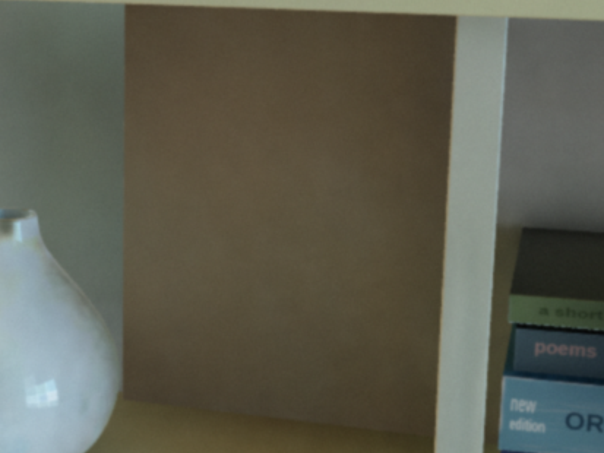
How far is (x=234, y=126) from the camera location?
0.684m

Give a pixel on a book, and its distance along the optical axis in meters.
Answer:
(584, 269), 0.590 meters

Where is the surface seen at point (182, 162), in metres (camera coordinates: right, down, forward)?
(-0.067, -0.035, 0.695)

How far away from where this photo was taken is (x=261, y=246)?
69.8 centimetres

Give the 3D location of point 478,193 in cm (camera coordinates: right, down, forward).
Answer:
(6.2, -1.2, 45.3)

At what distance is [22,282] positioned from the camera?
60.4 centimetres

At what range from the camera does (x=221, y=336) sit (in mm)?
715

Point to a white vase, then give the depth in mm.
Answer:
(15, 332), 591 mm

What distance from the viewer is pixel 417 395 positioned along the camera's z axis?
70.2cm

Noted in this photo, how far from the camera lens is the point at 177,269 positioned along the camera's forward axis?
2.329ft

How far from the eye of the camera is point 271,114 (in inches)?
26.74

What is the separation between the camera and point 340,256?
0.691m

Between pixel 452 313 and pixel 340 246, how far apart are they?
0.748 feet
